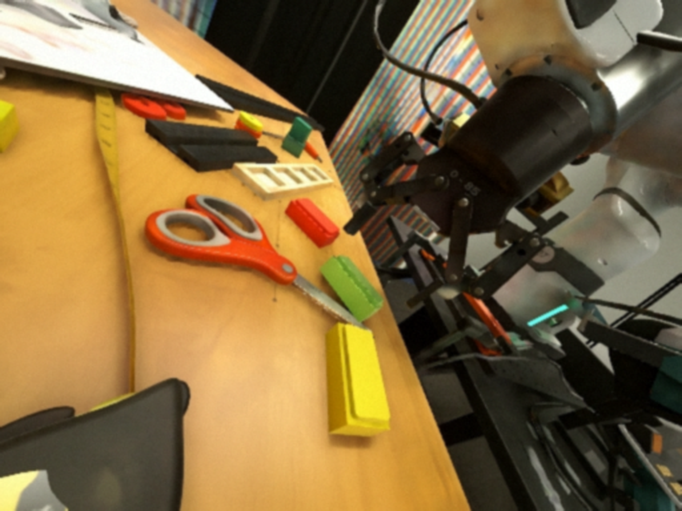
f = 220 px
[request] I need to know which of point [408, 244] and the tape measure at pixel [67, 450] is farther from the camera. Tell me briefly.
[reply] Farther: point [408, 244]
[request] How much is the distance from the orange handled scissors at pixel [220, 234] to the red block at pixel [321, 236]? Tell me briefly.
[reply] Roughly 4.4 inches.
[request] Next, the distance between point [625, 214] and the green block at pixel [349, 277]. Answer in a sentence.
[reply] It's about 18.4 inches.
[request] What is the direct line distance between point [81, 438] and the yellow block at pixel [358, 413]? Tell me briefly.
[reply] Around 4.2 inches.
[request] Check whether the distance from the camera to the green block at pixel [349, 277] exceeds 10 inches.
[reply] no
